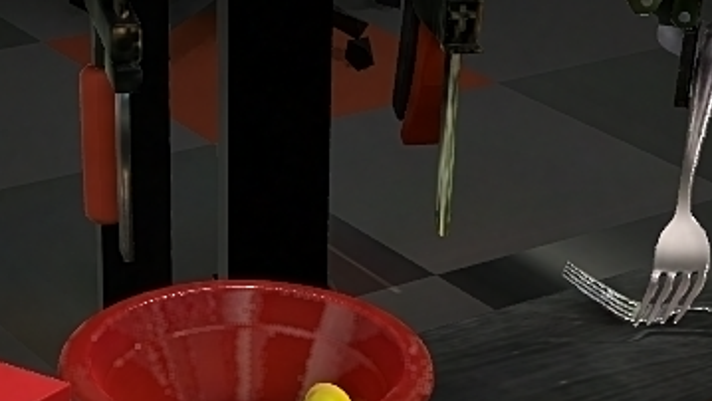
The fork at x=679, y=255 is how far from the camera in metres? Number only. 0.90
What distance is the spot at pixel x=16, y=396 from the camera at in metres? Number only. 0.64
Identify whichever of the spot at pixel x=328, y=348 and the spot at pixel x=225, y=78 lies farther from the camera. spot at pixel x=225, y=78
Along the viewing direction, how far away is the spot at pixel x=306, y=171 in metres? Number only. 1.34
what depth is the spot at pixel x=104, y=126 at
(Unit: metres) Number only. 1.27
